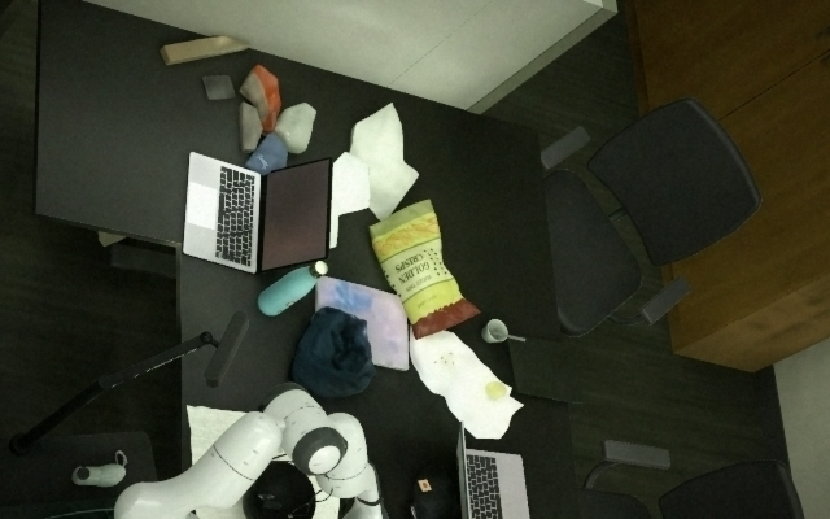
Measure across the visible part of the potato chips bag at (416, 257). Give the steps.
Real span ≈ 34.6 cm
Opposite edges: (395, 211), (448, 328)
Span in the image = √((448 - 395)² + (328 - 211)²) = 128 px
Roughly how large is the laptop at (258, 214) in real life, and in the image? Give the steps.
Real span ≈ 36.7 cm
Opposite edges: (184, 211), (330, 217)
Span in the image = √((330 - 184)² + (217 - 211)²) = 146 px
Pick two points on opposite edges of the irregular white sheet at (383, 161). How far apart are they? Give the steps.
Real span ≈ 24.7 cm
Opposite edges: (366, 118), (399, 201)
Span in the image = √((399 - 366)² + (201 - 118)²) = 89 px
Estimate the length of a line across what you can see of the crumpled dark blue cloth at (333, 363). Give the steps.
Real span ≈ 23.7 cm
Opposite edges: (320, 398), (353, 315)
Span in the image = √((353 - 320)² + (398 - 315)²) = 89 px
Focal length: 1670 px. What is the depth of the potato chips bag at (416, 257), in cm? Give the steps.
Depth = focal length × real span / span in the image = 1670 × 34.6 / 128 = 451.4 cm
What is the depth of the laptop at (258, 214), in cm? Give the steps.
Depth = focal length × real span / span in the image = 1670 × 36.7 / 146 = 419.8 cm
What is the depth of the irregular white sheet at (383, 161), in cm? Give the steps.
Depth = focal length × real span / span in the image = 1670 × 24.7 / 89 = 463.5 cm
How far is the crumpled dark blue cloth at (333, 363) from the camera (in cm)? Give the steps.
Depth = focal length × real span / span in the image = 1670 × 23.7 / 89 = 444.7 cm
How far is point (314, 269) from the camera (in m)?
4.027
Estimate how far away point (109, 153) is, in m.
4.116
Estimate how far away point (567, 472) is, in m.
4.583
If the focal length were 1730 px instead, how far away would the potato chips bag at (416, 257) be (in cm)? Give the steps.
Depth = focal length × real span / span in the image = 1730 × 34.6 / 128 = 467.6 cm
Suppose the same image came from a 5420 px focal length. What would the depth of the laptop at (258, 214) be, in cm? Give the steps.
Depth = focal length × real span / span in the image = 5420 × 36.7 / 146 = 1362.4 cm
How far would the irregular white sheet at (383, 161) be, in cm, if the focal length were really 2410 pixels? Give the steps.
Depth = focal length × real span / span in the image = 2410 × 24.7 / 89 = 668.8 cm
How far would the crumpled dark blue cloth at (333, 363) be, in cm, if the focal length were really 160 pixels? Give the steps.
Depth = focal length × real span / span in the image = 160 × 23.7 / 89 = 42.6 cm
